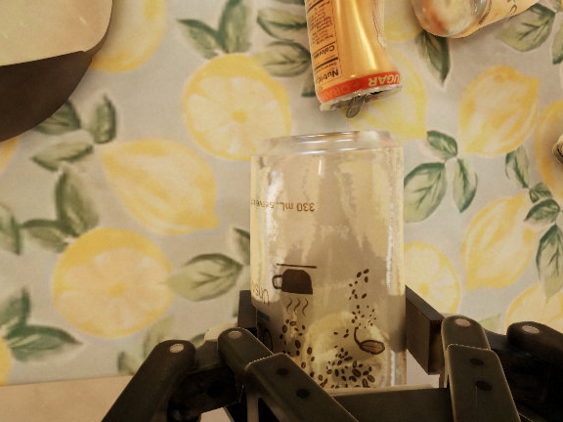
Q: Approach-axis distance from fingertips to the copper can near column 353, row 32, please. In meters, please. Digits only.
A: 0.054
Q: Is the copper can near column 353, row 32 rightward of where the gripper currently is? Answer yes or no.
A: yes
